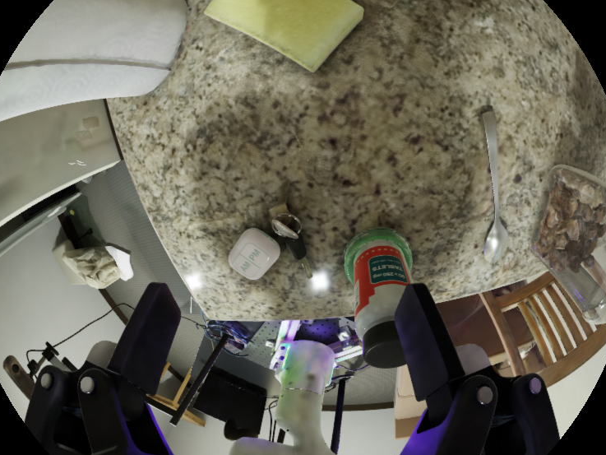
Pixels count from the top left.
camera range to the keys near [299, 252]: 23.2cm
the metal spoon near [495, 240] z distance from camera: 18.5cm
the green lid near [354, 245] z distance from camera: 21.5cm
